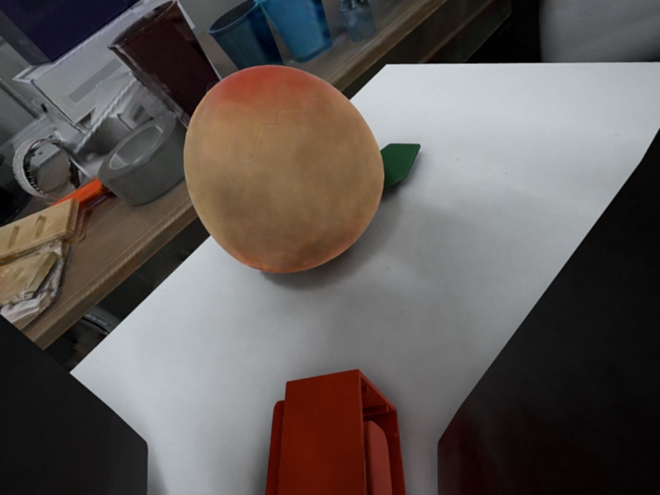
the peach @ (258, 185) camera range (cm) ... 11
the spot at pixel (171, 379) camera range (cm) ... 15
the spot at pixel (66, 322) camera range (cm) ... 39
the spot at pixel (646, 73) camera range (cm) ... 15
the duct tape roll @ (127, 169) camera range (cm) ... 41
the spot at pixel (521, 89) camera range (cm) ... 17
